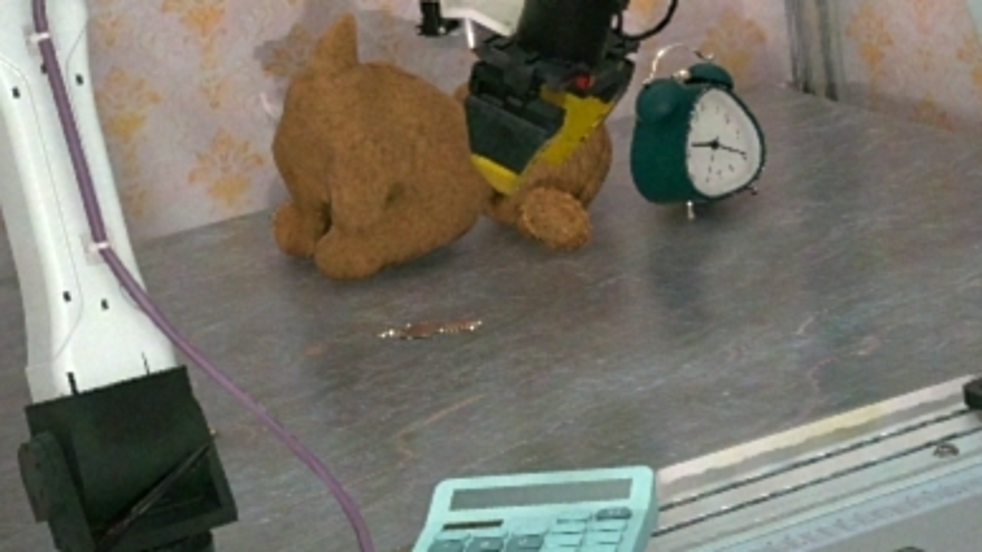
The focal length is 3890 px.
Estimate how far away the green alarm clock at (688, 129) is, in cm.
267.6
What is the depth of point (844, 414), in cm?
219.9
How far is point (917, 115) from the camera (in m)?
2.94
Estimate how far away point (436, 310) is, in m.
2.49
